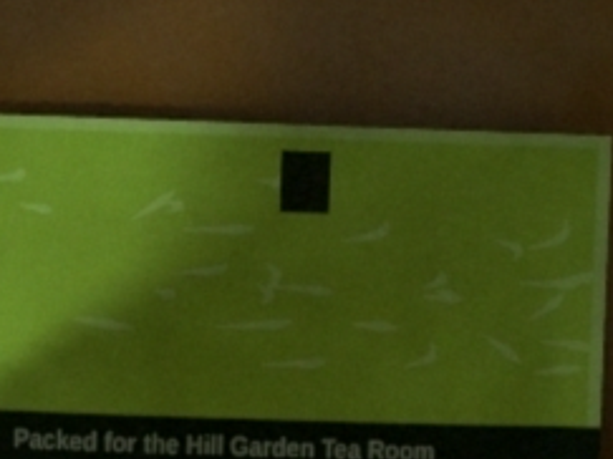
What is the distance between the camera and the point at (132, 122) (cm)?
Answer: That's 12.4 cm.
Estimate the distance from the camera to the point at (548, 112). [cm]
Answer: Around 13.3 cm.
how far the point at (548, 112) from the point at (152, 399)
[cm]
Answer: It comes to 4.8 cm.
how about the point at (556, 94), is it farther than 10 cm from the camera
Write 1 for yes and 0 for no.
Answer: 1
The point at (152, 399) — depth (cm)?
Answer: About 12.1 cm.
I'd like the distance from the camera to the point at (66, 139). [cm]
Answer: Roughly 12.3 cm from the viewpoint.
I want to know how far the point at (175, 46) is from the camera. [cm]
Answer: 12.8 cm, roughly.
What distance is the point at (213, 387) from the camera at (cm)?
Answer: The camera is 12.2 cm from the point at (213, 387).
